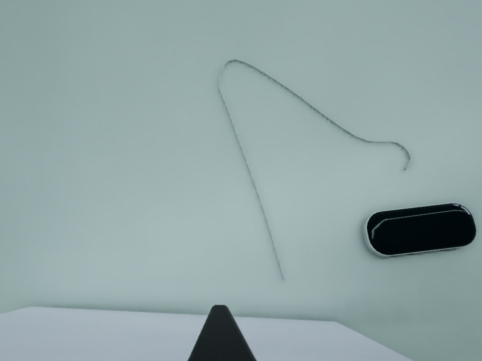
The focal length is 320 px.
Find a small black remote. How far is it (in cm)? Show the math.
Pixel: (405, 223)
Edge pixels: (363, 235), (474, 222)
Span in the image = sqrt((474 - 363)^2 + (235 - 222)^2) = 112 px
Actual span ≈ 11.9 cm
Depth = focal length * actual span / span in the image = 320 * 11.9 / 112 = 34.0 cm
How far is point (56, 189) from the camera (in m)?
0.37
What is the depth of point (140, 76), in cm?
39.6
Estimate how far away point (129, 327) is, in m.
0.25
